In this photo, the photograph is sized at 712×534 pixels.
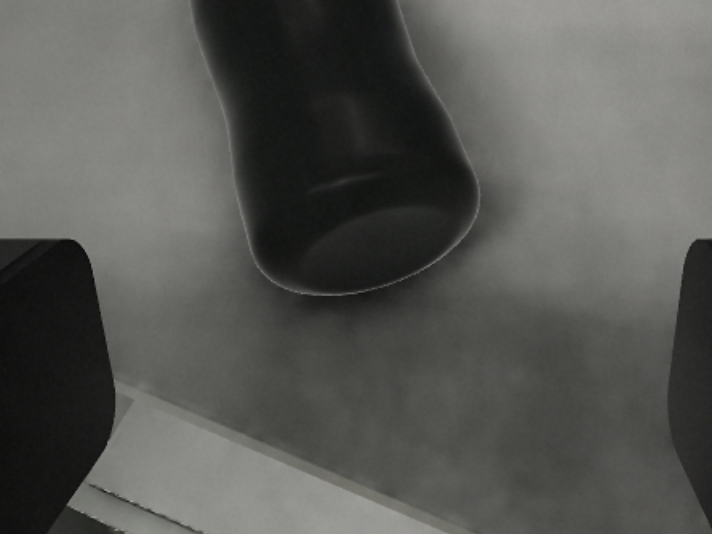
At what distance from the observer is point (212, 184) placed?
125mm

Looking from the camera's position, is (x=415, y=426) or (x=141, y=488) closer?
(x=415, y=426)

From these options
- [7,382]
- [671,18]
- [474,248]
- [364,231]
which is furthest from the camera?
[671,18]

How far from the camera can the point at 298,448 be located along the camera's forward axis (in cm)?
10.6

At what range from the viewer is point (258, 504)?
33.9cm

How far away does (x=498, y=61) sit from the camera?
136mm

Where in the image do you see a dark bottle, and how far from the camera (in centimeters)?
(336, 55), 9.7 centimeters

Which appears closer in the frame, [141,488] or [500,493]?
[500,493]

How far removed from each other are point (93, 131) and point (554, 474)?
89 mm

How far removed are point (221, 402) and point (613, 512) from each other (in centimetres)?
5.5

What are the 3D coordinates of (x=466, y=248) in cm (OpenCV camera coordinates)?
(1.7, -0.3, 11.9)

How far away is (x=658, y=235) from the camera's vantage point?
11.9cm

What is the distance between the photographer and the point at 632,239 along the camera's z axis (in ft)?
0.391

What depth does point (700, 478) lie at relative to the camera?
0.213ft

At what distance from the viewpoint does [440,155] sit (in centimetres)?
9.2

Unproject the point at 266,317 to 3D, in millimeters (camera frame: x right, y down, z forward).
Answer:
(-13, 7, 115)

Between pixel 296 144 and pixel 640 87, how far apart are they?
0.240ft

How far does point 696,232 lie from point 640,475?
4.1 cm
